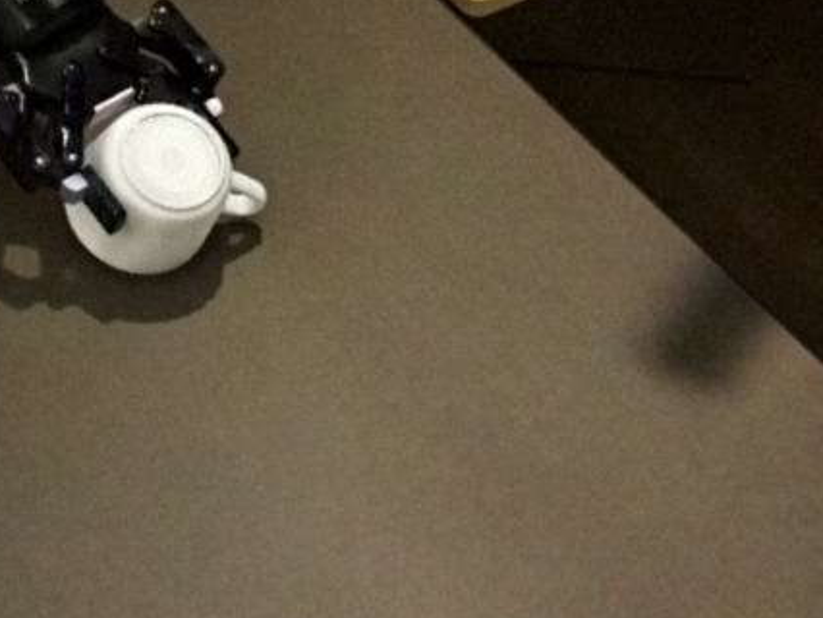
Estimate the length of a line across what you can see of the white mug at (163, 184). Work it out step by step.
Actual size ~ 10.6 cm
Endpoints: (87, 248), (221, 137)
Size in the image = sqrt((221 - 87)**2 + (248 - 137)**2) = 174 px
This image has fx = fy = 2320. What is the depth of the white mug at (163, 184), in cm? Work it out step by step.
Depth = focal length * actual size / size in the image = 2320 * 10.6 / 174 = 141.3 cm
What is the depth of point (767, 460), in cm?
139.1
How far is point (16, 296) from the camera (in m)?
1.383
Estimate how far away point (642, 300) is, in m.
1.457
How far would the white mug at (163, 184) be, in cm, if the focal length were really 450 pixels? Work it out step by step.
Depth = focal length * actual size / size in the image = 450 * 10.6 / 174 = 27.4 cm
